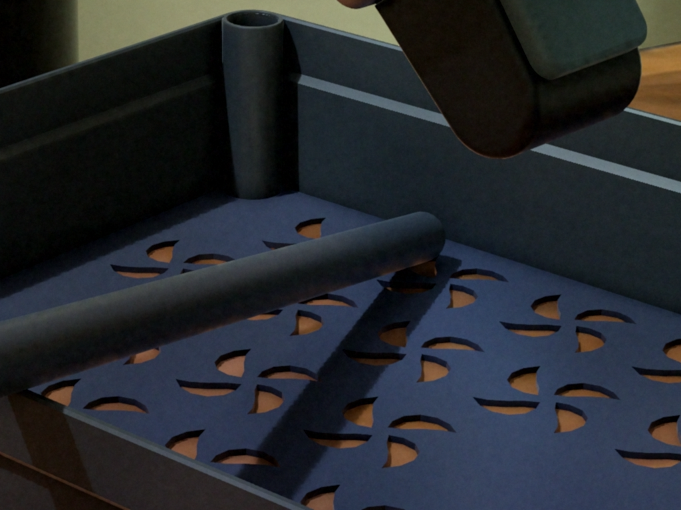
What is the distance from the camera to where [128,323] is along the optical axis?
1.353 feet

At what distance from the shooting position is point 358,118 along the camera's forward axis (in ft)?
1.914

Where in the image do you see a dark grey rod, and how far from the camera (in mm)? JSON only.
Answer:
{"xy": [316, 266], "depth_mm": 488}

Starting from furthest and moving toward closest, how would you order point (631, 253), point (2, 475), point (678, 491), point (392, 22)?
point (631, 253)
point (678, 491)
point (2, 475)
point (392, 22)

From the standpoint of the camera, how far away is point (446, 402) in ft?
1.615

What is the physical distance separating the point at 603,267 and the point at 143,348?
6.36 inches

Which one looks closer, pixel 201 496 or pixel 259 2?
pixel 201 496

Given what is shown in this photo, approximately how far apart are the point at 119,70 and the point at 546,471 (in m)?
0.165

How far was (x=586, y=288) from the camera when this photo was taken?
55.0 centimetres

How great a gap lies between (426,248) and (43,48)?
8.37 inches

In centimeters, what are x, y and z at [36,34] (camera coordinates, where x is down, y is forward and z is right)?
(-6.8, 70.9, -9.4)

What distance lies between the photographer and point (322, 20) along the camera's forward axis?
1547 mm

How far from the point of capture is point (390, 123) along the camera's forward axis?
57.7cm

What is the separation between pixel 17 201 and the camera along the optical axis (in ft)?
1.785

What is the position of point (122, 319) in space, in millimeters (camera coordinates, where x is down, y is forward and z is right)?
(12, 411, -39)

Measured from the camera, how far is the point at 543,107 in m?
0.278

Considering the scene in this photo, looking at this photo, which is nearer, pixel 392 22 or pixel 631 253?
pixel 392 22

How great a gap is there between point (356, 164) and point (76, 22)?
7.41 inches
